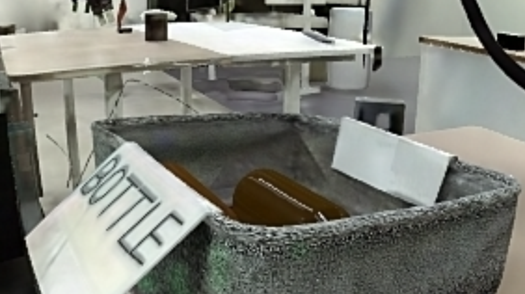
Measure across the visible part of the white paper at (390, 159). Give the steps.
True size ≈ 4.7 cm
Endpoints: (380, 189), (400, 135)
Size in pixels = √((400 − 380)² + (189 − 135)²) = 58 px
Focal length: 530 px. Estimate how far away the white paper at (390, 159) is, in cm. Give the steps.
Depth = focal length × true size ÷ size in pixels = 530 × 4.7 ÷ 58 = 42.9 cm
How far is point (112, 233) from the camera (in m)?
0.25
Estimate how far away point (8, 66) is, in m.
1.23
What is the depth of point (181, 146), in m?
0.48
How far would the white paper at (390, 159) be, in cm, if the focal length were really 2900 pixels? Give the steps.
Depth = focal length × true size ÷ size in pixels = 2900 × 4.7 ÷ 58 = 235.0 cm
